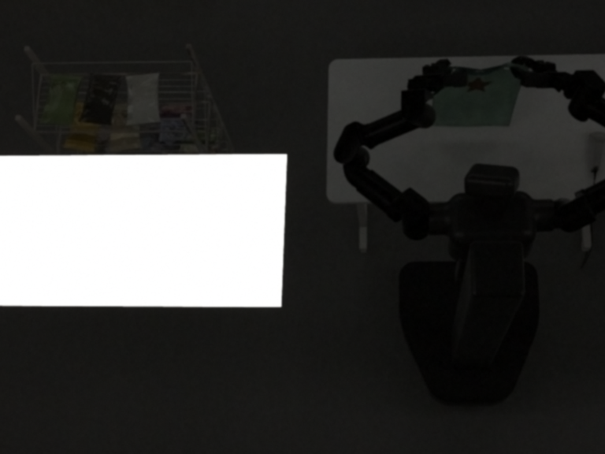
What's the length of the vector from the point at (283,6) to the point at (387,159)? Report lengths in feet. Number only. 4.7
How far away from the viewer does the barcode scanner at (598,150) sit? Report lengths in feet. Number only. 11.5
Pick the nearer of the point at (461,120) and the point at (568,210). point at (568,210)
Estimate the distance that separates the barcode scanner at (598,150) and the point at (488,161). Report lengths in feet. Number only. 1.3
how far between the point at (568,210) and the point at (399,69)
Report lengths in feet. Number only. 3.8
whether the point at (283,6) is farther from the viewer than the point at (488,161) Yes.
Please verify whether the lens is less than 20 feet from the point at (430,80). Yes.
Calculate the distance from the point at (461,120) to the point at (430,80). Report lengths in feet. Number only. 2.1
